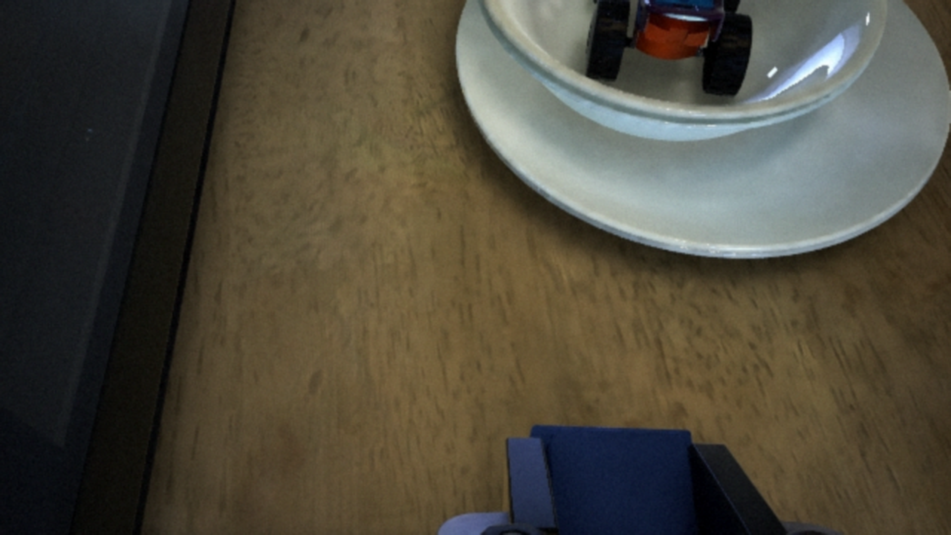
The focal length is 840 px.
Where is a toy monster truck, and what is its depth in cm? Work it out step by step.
Position in the image: (609, 26)
Opposite edges: (588, 30), (750, 51)
Size in pixels = √((750 - 588)² + (51 - 30)²) = 163 px
True size ≈ 5.3 cm
Distance from the camera = focal length · true size / size in pixels = 840 · 5.3 / 163 = 27.3 cm
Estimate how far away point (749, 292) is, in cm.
26.6
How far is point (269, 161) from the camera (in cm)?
29.3
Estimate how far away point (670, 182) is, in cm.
28.1
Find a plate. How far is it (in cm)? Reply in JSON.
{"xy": [627, 237], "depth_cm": 25.6}
